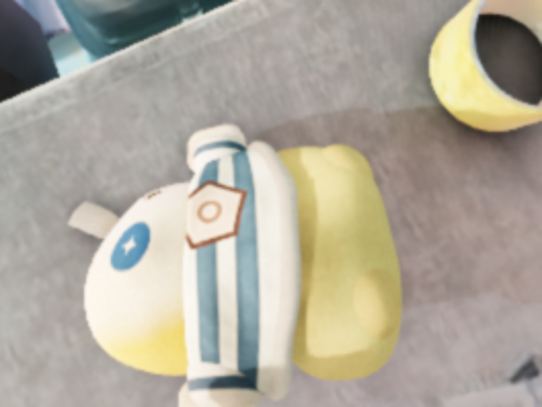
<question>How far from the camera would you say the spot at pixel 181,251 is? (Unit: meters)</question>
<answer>0.195 meters or so.</answer>
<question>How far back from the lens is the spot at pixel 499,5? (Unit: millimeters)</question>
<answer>290 millimeters.</answer>
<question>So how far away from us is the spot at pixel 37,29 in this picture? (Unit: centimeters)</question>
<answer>58.4 centimeters, roughly.</answer>
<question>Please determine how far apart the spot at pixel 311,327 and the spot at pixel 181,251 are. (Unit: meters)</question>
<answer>0.063 meters</answer>
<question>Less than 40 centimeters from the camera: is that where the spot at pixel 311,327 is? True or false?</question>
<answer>true</answer>
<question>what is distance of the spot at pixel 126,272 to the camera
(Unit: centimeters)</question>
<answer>It's roughly 19.5 centimeters from the lens.</answer>
